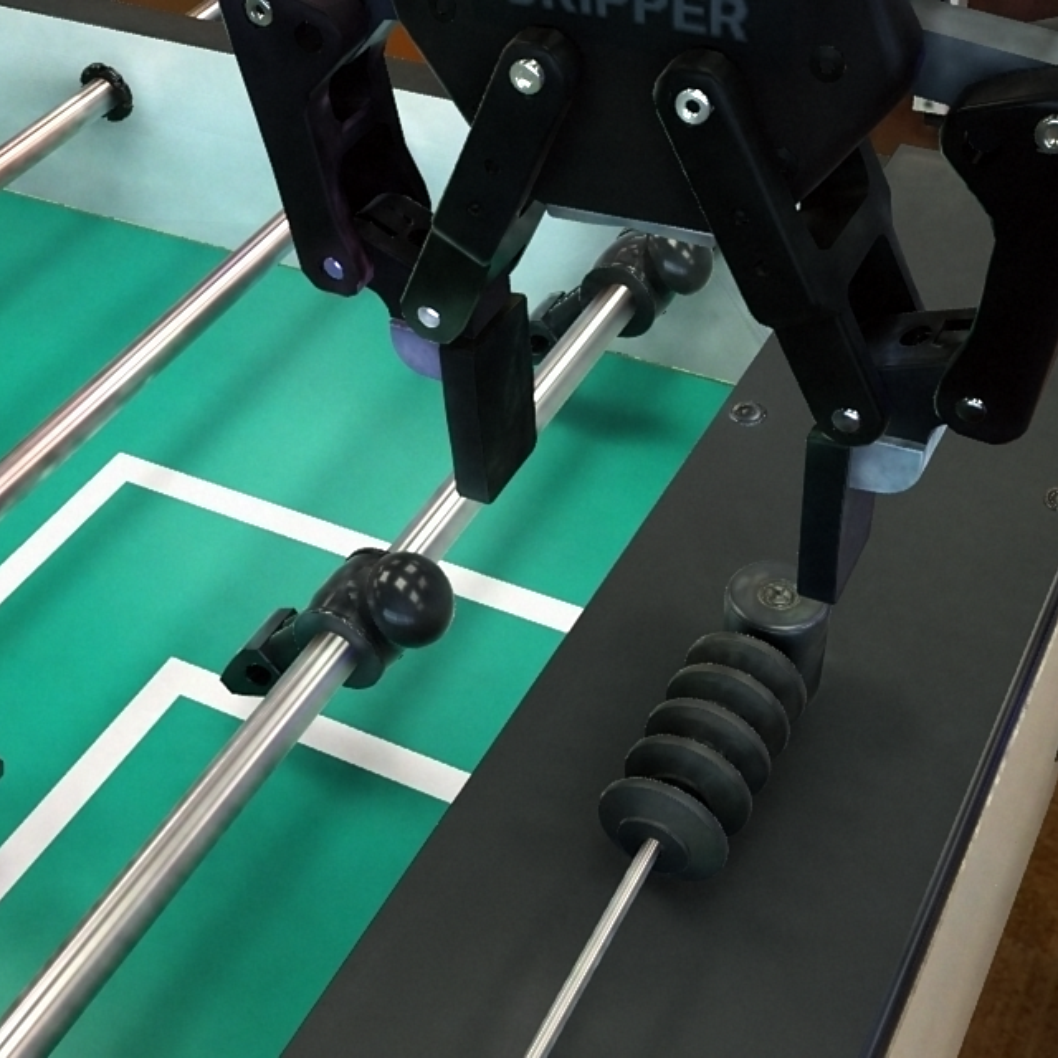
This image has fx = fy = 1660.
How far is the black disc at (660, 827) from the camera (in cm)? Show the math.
True size ~ 3.2 cm
Edge pixels: (603, 792), (723, 866)
Size in the image = sqrt((723 - 603)**2 + (866 - 792)**2) = 141 px
Distance = focal length * true size / size in the image = 1660 * 3.2 / 141 = 37.7 cm
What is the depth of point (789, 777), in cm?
41.5
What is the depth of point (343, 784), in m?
0.57
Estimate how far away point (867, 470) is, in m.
0.27
